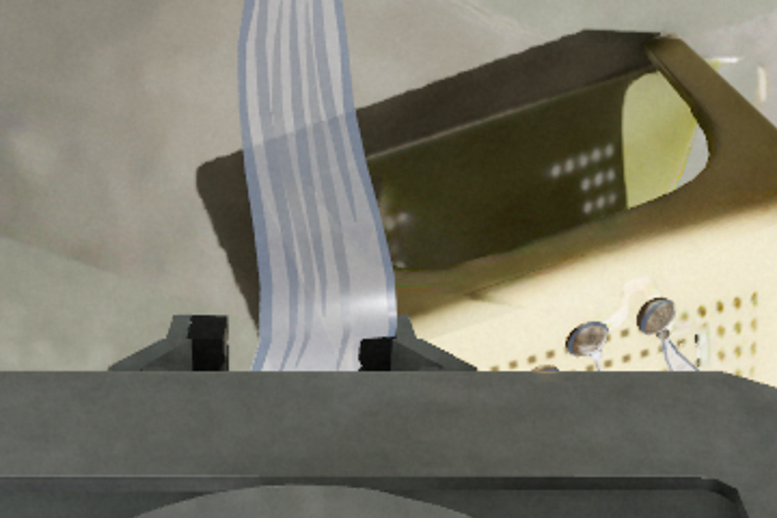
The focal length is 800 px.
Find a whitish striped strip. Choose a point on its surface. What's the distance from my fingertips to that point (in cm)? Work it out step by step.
Where the fingertips would meet: at (291, 336), depth ≈ 22.1 cm
Whitish striped strip: at (333, 238), depth ≈ 19.2 cm
Forward = object depth - fingertip depth = 19.2 - 22.1 = -2.9 cm
Right of the fingertips ≈ 1.0 cm
Down from the fingertips ≈ -2.6 cm
Straight-line distance = sqrt(forward^2 + right^2 + down^2) = sqrt((-2.9)^2 + 1.0^2 + (-2.6)^2) = 4.0 cm
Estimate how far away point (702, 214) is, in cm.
43.1
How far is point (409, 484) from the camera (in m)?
0.134
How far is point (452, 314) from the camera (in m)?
0.433
